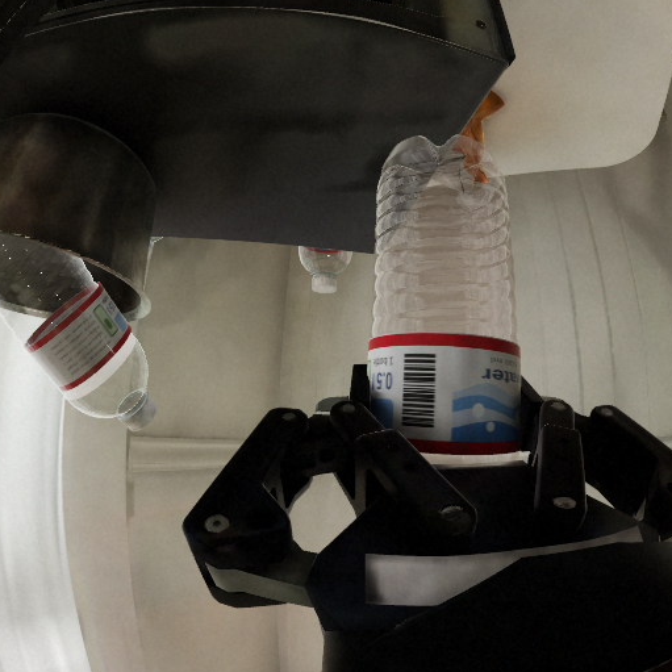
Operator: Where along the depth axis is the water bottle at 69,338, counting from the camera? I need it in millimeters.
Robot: 170 mm.
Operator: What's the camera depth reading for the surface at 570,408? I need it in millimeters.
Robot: 111 mm.
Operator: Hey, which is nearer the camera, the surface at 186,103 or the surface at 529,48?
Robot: The surface at 186,103.
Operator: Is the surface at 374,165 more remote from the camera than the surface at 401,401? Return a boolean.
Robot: True
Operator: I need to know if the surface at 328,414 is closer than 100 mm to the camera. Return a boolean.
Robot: False
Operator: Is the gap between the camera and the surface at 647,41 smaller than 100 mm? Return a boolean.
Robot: False
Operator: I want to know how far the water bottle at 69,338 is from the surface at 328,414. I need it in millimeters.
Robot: 152 mm.
